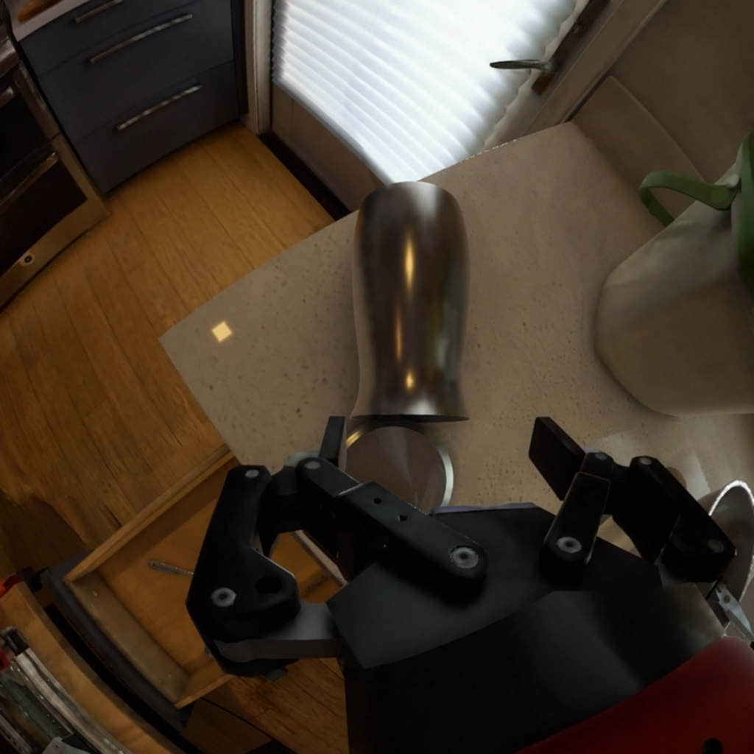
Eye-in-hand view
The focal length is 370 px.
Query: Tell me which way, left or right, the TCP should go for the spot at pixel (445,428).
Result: right
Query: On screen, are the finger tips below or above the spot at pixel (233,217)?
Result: Below
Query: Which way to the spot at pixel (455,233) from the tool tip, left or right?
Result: right
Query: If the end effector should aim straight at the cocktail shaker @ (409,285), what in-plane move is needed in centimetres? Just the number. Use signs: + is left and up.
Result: [+0.8, +5.8]
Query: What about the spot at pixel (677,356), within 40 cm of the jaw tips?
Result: Yes
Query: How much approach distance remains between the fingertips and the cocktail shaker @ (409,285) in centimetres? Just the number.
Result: 6.5
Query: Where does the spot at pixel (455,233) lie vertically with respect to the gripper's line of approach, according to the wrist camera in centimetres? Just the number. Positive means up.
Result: +9.2
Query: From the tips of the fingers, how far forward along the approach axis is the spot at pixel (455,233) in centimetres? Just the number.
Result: 9.0
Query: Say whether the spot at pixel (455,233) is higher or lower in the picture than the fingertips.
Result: Higher
